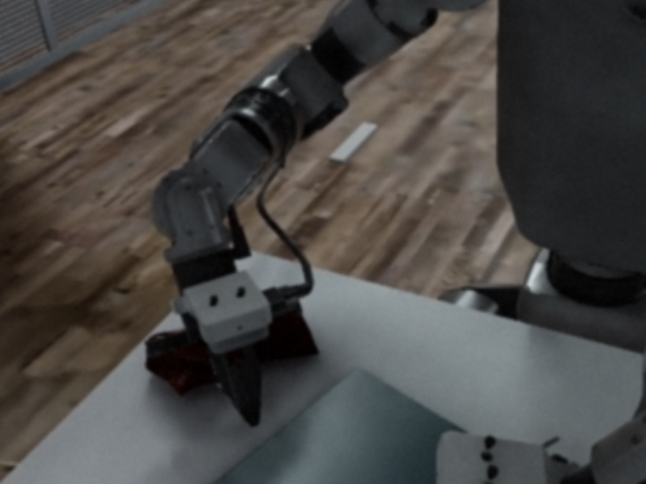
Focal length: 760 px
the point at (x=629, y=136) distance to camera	56.9 cm
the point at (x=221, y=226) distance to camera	57.0 cm
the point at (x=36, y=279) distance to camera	205.1 cm
